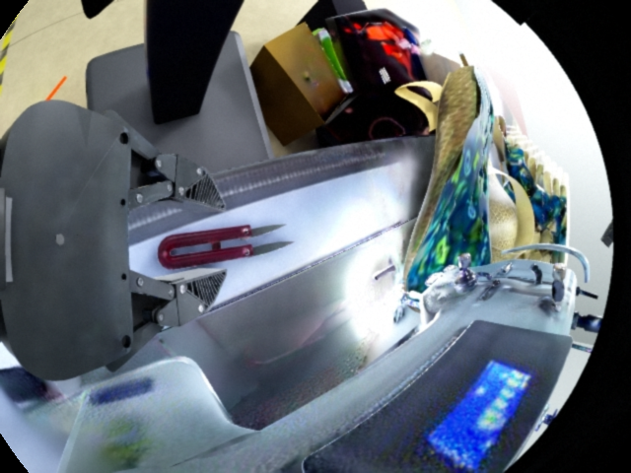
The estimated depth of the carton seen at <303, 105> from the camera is 80.0 centimetres.
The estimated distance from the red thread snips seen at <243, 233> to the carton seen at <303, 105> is 72.9 centimetres.
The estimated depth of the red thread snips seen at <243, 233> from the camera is 22.3 centimetres.
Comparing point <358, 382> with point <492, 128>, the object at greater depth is point <492, 128>.
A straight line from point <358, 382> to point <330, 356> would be 17.3 centimetres long.
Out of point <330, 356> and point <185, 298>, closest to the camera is point <185, 298>.
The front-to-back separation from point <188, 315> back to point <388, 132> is 70.1 centimetres.
